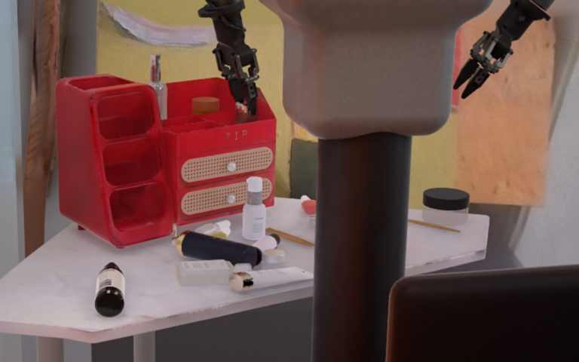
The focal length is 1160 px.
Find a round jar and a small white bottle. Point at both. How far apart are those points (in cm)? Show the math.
Round jar: pixel (462, 218), depth ≈ 206.9 cm
Small white bottle: pixel (255, 213), depth ≈ 194.4 cm
Difference across the image ≈ 36.5 cm
Depth difference = 206.9 - 194.4 = 12.5 cm
Total distance = sqrt(difference across the image^2 + depth difference^2) = sqrt(36.5^2 + 12.5^2) = 38.6 cm
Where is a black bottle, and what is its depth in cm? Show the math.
Pixel: (115, 282)
Opposite edges: (95, 291), (124, 292)
Size in the image = sqrt((124 - 95)^2 + (292 - 291)^2) = 29 px
Actual size ≈ 3.9 cm
Distance = focal length * actual size / size in the image = 1160 * 3.9 / 29 = 156.0 cm
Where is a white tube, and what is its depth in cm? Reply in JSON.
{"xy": [294, 274], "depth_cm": 175.8}
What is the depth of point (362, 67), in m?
1.498
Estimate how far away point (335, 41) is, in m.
1.480
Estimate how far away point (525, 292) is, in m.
1.052
